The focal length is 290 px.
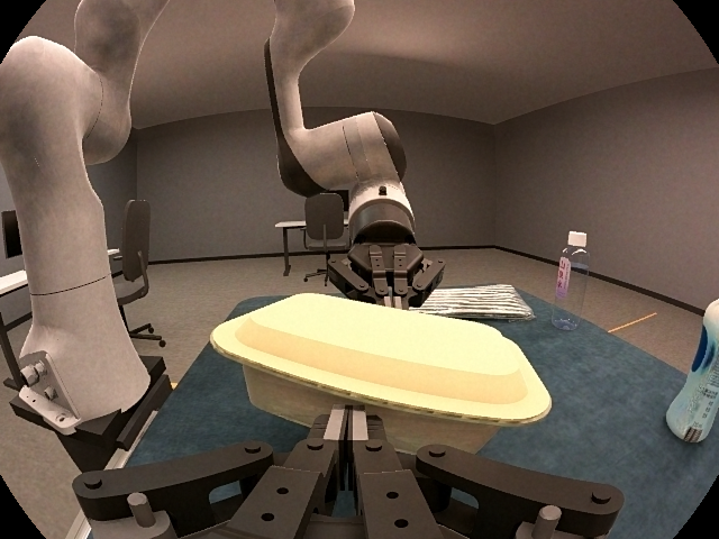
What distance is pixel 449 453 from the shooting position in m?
0.067

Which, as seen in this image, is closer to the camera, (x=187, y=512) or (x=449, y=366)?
(x=187, y=512)

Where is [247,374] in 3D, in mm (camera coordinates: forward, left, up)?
(144, 63, -59)

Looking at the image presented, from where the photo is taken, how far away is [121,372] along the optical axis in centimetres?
22.1

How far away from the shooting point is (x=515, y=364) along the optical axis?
12.2 cm

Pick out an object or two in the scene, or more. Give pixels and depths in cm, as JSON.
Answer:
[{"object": "clear plastic water bottle", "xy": [563, 307], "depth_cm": 41.4}]

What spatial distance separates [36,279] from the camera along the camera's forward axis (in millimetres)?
145

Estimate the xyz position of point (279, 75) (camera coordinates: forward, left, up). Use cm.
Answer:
(31.2, 10.8, 26.1)

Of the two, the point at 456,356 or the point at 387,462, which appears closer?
the point at 387,462

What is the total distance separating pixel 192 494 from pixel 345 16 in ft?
1.491

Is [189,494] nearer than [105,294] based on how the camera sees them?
Yes

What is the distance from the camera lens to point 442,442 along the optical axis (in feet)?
0.391

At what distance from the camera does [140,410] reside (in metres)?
0.234

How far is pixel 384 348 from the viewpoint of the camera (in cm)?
13.1

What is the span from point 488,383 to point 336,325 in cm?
8.6

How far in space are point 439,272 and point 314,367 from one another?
19.3cm

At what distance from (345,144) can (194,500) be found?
37.6 cm

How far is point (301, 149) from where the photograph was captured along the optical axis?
35.8 cm
